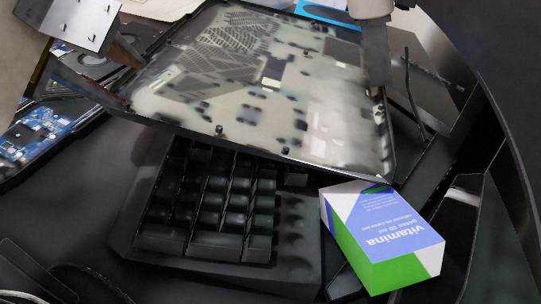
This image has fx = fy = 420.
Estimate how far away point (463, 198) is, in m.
0.351
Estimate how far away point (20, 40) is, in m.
0.179
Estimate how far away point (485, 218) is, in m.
0.368
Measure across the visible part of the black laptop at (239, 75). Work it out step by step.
Physical size ≈ 26.4 cm
Edges: (143, 52), (389, 112)
Size in the image = √((389 - 143)² + (112 - 52)²) = 253 px
